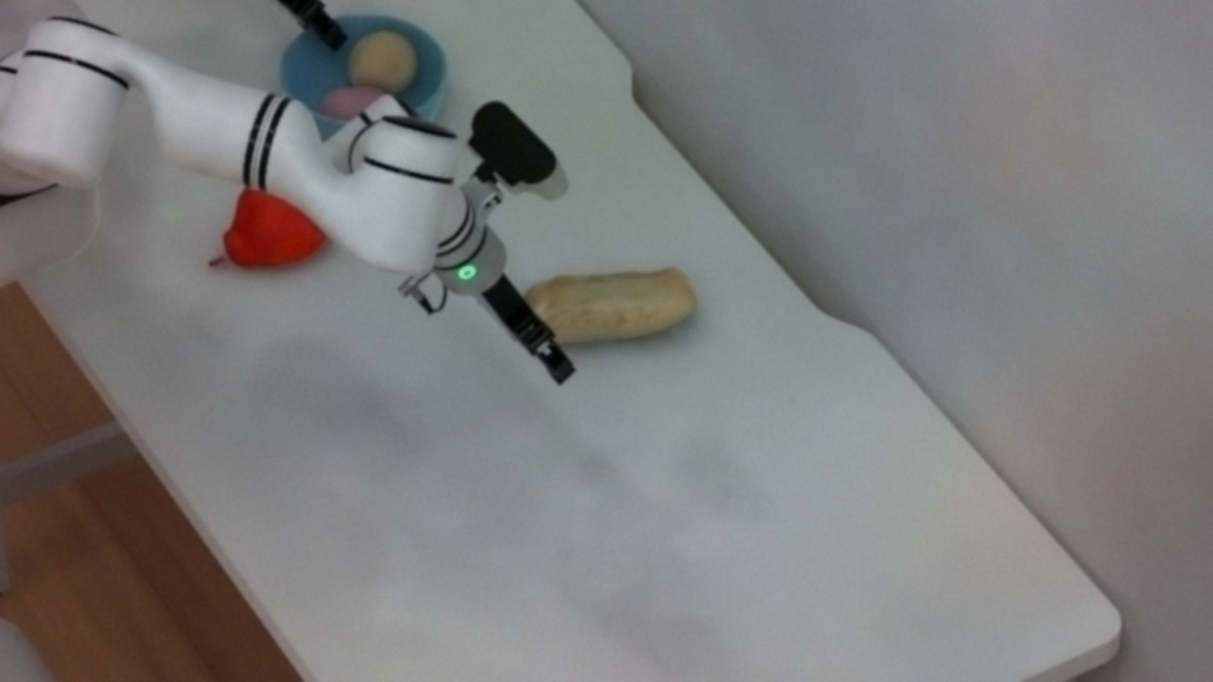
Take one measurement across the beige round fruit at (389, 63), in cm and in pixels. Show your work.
Real span ≈ 6.1 cm
Edge pixels: (350, 55), (416, 69)
Span in pixels = sqrt((416 - 350)^2 + (69 - 55)^2) = 67 px
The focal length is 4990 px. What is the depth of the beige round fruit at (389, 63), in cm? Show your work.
Distance from the camera = focal length * real span / span in pixels = 4990 * 6.1 / 67 = 454.3 cm
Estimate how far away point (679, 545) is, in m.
4.12
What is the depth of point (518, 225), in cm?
440.1
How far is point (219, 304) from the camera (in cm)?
432.9
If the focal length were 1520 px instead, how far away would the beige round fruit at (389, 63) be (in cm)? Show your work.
Distance from the camera = focal length * real span / span in pixels = 1520 * 6.1 / 67 = 138.4 cm
